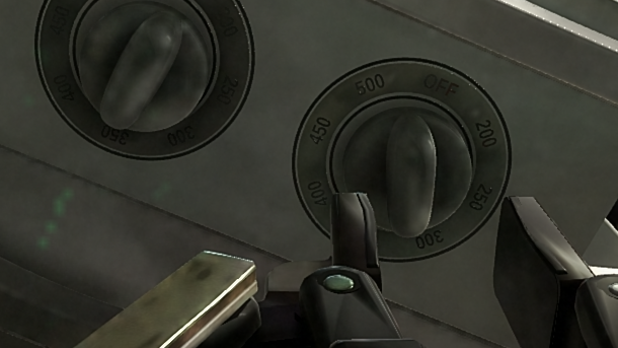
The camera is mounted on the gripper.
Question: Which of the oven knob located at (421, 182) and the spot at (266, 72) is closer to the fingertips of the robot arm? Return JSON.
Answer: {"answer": "oven knob located at (421, 182)"}

